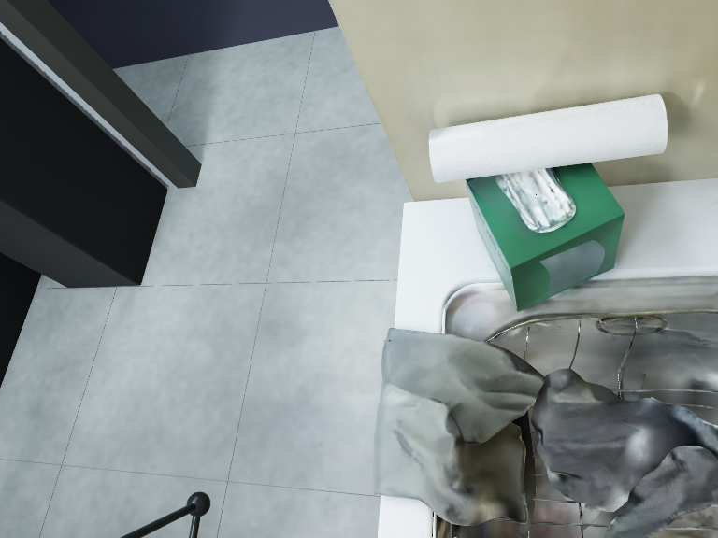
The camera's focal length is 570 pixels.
Q: Camera distance of the spot at pixel <448, 262>?
A: Roughly 0.703 metres.
Q: Estimate the distance from the camera to the large wire dish rack at <688, 311>.
A: Roughly 0.606 metres.
Q: Please determine how far apart the white paper towel roll at <571, 131> and the large wire dish rack at <688, 311> are.
A: Roughly 0.245 metres.
Q: Report the point-to-point distance between the dark grey cloth at <621, 468> and the spot at pixel <359, 296>.
A: Roughly 1.099 metres.
Q: Any idea how far the spot at pixel <180, 425> is from the spot at pixel <632, 115>?
A: Roughly 1.546 metres.
Q: Is it the case that the dark grey cloth at <621, 468> lies farther from the camera than the white paper towel roll at <571, 131>? Write 1 for yes and 0 for no.
A: 1
Q: Quick sanity check: the spot at pixel <590, 360> more than 0.4 metres out from the camera? Write 1 for yes and 0 for no.
A: 1
Q: the spot at pixel <657, 14> vs the spot at pixel <359, 296>, which is further away
A: The spot at pixel <359, 296>.
